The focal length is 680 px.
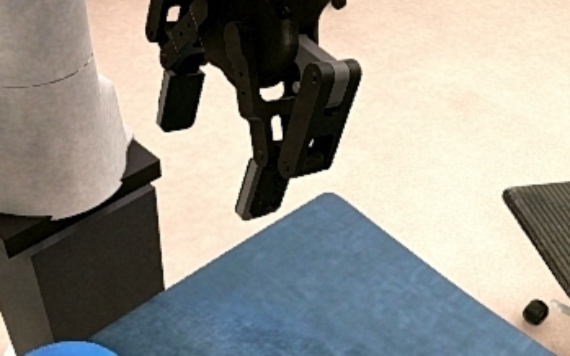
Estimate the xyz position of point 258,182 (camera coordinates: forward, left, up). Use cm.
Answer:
(34.5, 1.3, -0.2)

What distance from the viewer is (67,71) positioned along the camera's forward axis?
23.55 inches

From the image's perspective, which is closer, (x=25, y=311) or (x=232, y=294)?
(x=232, y=294)

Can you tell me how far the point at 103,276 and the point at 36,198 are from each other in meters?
0.134

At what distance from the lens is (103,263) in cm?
74.1

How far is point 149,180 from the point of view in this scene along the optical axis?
0.739 meters

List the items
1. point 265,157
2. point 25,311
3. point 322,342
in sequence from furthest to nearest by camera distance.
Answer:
point 25,311 > point 322,342 > point 265,157

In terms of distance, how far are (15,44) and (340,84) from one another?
1.177ft

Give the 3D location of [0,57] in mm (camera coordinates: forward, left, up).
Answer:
(566, 223, 95)

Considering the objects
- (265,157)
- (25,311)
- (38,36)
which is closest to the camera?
(265,157)

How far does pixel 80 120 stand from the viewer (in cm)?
63.5

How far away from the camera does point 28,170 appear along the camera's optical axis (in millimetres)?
639

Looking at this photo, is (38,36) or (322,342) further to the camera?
(322,342)

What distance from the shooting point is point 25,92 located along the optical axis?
59.0 cm

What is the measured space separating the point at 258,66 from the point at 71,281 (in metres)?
0.474

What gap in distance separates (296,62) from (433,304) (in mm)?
393

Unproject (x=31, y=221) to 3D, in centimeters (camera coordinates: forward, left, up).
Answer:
(65.9, 23.2, -4.0)

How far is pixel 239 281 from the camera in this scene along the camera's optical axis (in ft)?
2.119

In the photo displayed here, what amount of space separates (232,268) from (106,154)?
0.166 meters

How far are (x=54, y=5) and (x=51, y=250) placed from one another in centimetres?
24.0

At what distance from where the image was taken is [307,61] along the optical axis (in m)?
0.303

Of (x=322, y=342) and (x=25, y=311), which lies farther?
(x=25, y=311)

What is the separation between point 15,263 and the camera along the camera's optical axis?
711mm
